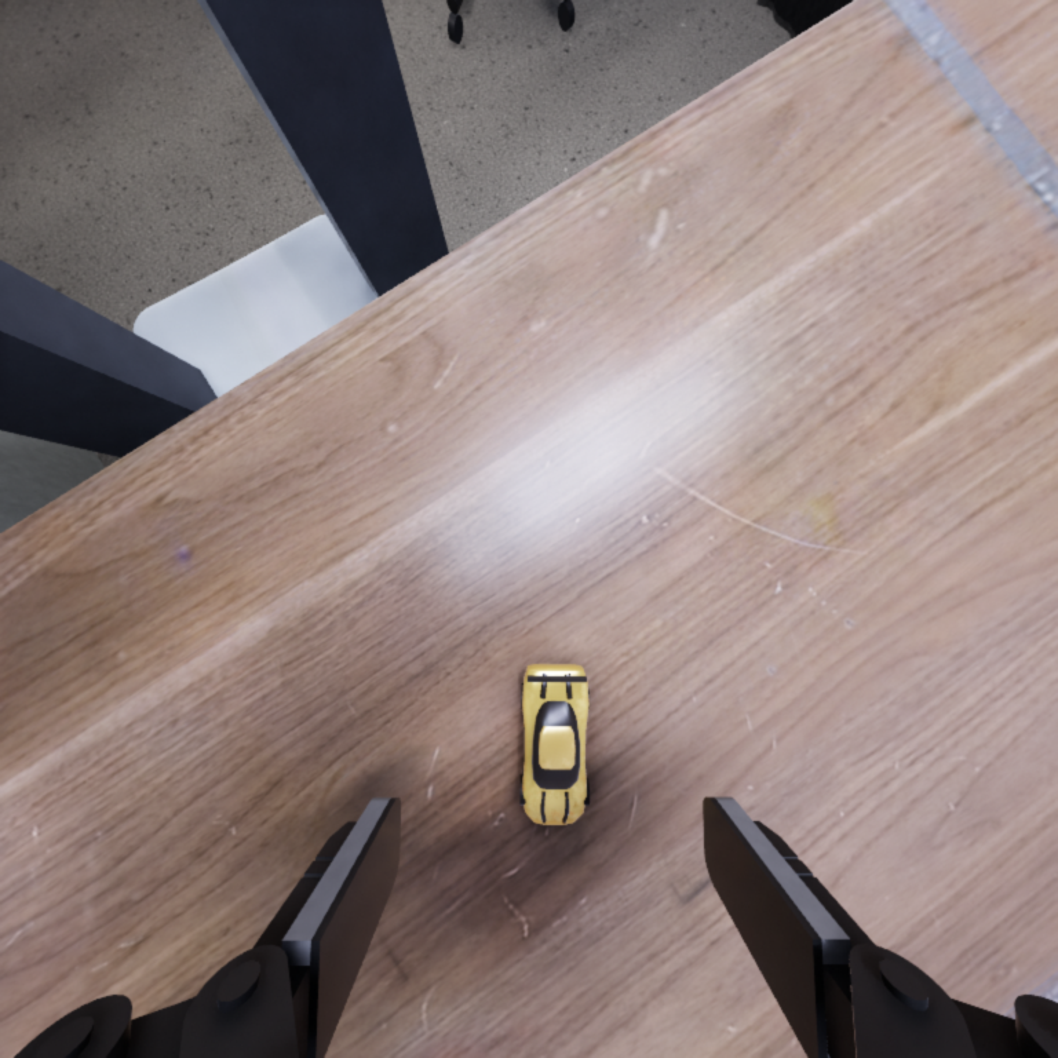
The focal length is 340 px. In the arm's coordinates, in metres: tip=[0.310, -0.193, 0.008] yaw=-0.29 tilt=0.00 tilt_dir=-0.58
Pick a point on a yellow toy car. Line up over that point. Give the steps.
Yellow toy car: pixel (559, 688)
Going straight down, the gripper lands at: (543, 735)
Error right in the picture ≈ 0.007 m
Error up in the picture ≈ 0.017 m
Picture right, in the arm's axes = (cos(yaw), sin(yaw)) = (cos(-0.29), sin(-0.29)) = (0.958, -0.286)
Picture up, in the arm's axes = (-sin(yaw), cos(yaw)) = (0.286, 0.958)
Move = error right × picture right + error up × picture up = 0.007 × (0.958, -0.286) + 0.017 × (0.286, 0.958) = (0.012, 0.014) m
New position = tip + move = (0.310, -0.193) + (0.012, 0.014) = (0.322, -0.179) m
Length of the move = √(0.012² + 0.014²) = 0.018 m
Already lined up (within 0.02 m)? 0.018 < 0.02, so yes
